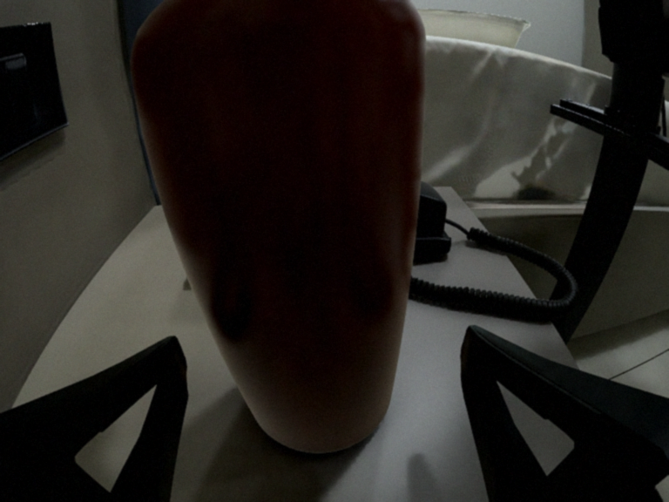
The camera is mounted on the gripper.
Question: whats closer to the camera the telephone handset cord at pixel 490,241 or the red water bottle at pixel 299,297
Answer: The red water bottle.

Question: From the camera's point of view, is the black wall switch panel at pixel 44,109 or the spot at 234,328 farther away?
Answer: The black wall switch panel at pixel 44,109.

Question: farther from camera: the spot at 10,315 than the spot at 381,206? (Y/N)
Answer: Y.

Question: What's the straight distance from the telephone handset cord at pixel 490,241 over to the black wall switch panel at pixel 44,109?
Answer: 38.8 centimeters.

